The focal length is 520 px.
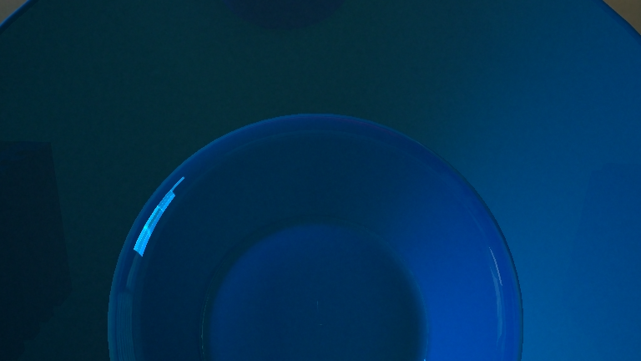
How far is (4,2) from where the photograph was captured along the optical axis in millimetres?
197

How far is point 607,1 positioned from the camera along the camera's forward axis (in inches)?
8.15

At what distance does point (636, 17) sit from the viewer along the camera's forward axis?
0.671ft

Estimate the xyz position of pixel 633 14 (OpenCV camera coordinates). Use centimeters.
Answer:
(12.2, -6.5, 20.5)

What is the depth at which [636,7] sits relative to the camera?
206mm

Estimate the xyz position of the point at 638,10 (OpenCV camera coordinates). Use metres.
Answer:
(0.125, -0.067, 0.206)

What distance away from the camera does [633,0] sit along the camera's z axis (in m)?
0.21

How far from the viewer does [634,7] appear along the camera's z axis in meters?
0.21

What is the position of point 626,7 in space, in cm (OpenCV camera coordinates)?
(12.0, -6.8, 20.6)

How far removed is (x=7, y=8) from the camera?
0.20 meters

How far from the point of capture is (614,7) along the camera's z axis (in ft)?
0.68

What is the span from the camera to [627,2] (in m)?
0.21
